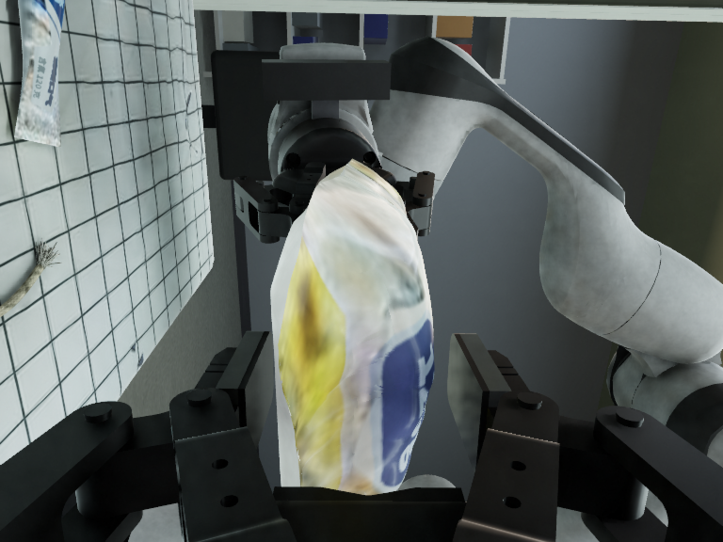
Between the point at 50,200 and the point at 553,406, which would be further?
the point at 50,200

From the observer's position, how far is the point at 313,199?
5.09 inches

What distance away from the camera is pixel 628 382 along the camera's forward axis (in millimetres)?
585

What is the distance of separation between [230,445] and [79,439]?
0.031 m

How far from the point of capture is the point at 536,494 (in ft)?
0.255

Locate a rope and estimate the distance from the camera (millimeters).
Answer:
(24, 290), 378 millimeters

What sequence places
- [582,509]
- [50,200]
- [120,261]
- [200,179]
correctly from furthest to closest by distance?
[200,179], [120,261], [50,200], [582,509]

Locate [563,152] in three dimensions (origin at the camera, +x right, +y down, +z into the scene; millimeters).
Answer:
(183, -107, 488)

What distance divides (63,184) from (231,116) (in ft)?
3.476

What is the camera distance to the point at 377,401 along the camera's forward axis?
5.43 inches

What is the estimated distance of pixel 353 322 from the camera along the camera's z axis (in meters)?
0.126

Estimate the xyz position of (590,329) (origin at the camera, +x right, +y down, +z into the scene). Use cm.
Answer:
(23.1, 5.9, 54.1)

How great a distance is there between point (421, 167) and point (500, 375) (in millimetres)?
389

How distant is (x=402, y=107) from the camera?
482 millimetres

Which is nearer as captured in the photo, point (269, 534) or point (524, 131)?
point (269, 534)

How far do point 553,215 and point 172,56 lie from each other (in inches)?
19.62

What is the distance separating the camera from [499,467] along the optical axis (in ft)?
0.275

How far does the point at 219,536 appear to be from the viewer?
6.7 cm
